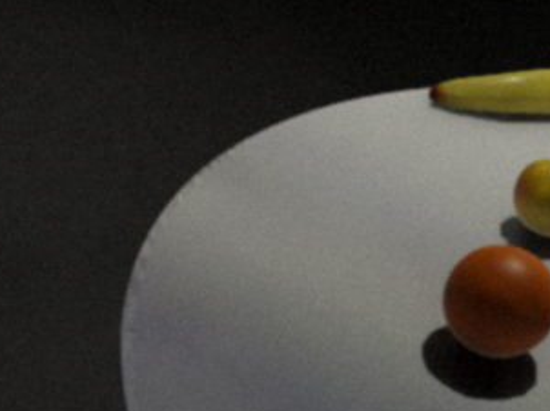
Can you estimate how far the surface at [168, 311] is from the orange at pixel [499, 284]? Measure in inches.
8 inches

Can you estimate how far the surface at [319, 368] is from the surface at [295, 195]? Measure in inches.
8 inches

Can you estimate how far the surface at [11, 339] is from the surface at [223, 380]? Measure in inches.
71 inches

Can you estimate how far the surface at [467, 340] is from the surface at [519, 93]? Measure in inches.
16 inches

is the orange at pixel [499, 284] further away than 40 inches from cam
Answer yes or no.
no

